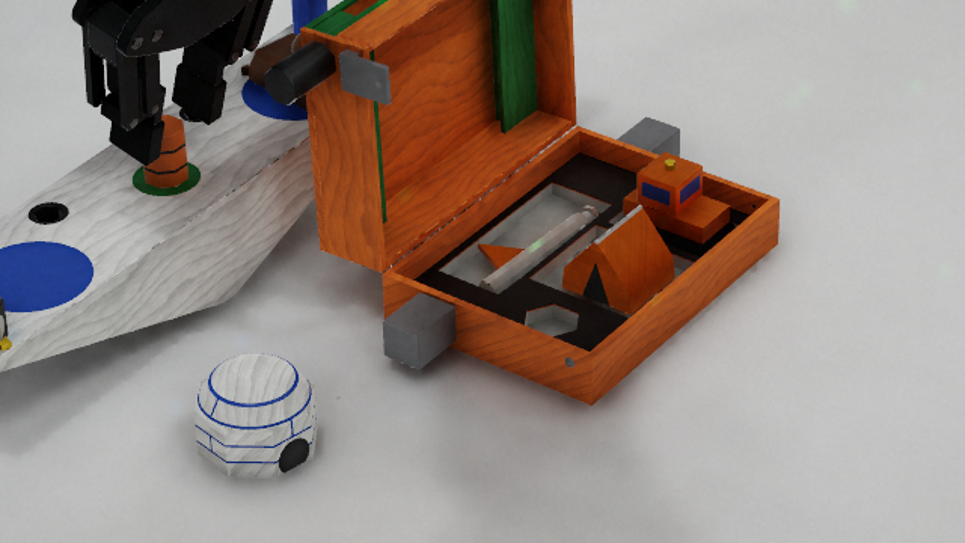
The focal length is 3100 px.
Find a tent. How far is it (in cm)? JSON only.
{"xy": [631, 266], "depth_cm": 107.2}
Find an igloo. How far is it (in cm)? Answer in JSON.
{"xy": [254, 439], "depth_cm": 100.0}
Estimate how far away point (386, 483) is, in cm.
100.6
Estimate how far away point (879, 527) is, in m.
0.983
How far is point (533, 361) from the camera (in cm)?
104.3
